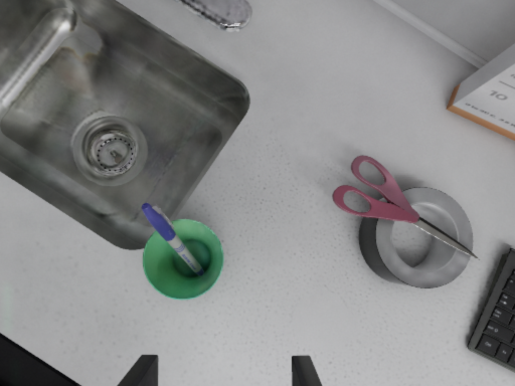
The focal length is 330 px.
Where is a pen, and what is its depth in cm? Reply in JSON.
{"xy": [184, 251], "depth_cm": 34.9}
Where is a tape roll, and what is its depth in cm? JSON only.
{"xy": [380, 235], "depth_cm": 37.3}
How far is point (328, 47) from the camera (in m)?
0.445
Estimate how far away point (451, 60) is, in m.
0.455
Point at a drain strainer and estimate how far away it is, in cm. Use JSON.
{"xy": [108, 149], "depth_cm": 59.9}
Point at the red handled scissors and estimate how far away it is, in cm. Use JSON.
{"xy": [399, 210], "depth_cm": 37.1}
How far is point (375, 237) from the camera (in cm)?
37.3
